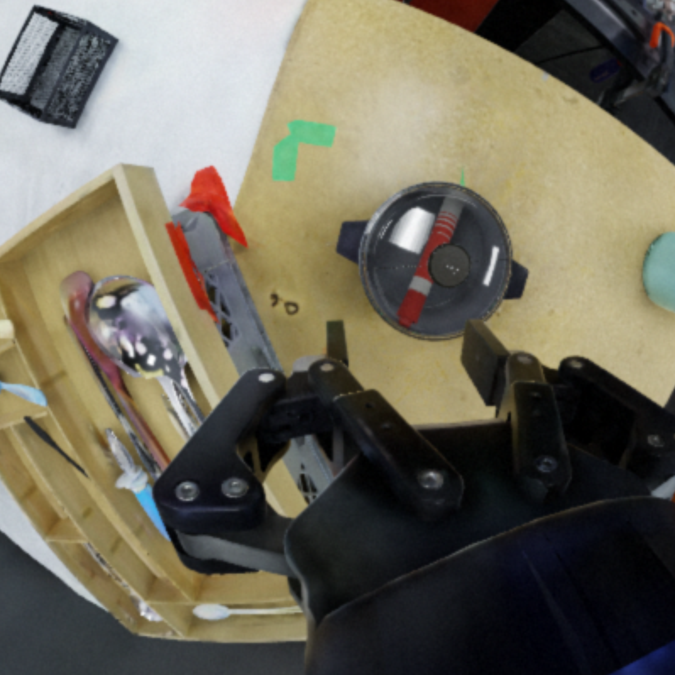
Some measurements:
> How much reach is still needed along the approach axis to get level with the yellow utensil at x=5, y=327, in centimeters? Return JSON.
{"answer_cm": 5.1}
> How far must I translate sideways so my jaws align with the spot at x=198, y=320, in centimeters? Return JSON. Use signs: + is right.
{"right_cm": -11.5}
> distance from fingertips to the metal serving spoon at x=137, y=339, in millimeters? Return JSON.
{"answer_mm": 176}
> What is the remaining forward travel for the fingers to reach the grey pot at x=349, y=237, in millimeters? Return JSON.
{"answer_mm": 146}
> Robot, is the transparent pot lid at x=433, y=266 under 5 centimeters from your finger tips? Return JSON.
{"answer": false}
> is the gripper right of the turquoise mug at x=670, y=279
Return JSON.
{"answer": false}
